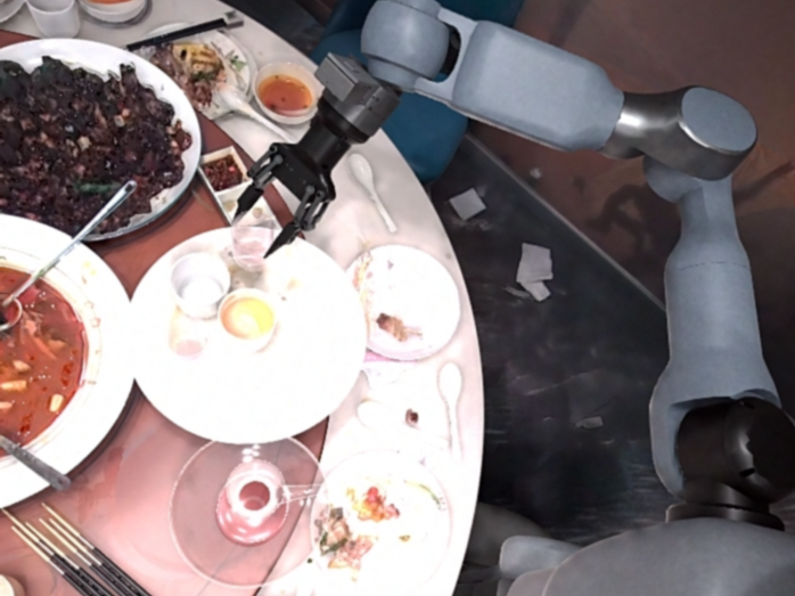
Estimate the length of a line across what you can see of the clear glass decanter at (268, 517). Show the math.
Actual size ≈ 20.0 cm
Edges: (180, 473), (318, 543)
Apparent size = sqrt((318 - 180)^2 + (543 - 473)^2) = 155 px
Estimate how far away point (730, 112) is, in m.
0.691
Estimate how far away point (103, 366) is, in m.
0.808
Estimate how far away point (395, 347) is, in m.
1.048
